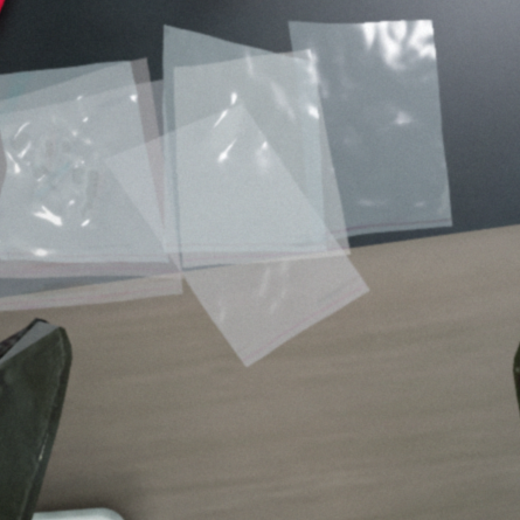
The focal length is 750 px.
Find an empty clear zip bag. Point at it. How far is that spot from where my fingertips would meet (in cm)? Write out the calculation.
Where the fingertips would meet: at (287, 322), depth ≈ 14.0 cm
Empty clear zip bag: at (138, 285), depth ≈ 35.6 cm
Forward = object depth - fingertip depth = 35.6 - 14.0 = 21.6 cm
Right of the fingertips ≈ -7.1 cm
Down from the fingertips ≈ 2.3 cm
Distance = √(forward² + right² + down²) = √(21.6² + (-7.1)² + 2.3²) = 22.9 cm
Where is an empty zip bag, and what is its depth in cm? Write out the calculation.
Location: (210, 181)
Edges: (243, 45), (245, 251)
Apparent size = √((245 - 243)² + (251 - 45)²) = 206 px
True size ≈ 9.5 cm
Distance = focal length × true size / apparent size = 750 × 9.5 / 206 = 34.6 cm
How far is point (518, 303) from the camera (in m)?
0.38
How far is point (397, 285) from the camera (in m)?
0.37
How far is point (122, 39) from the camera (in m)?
0.34
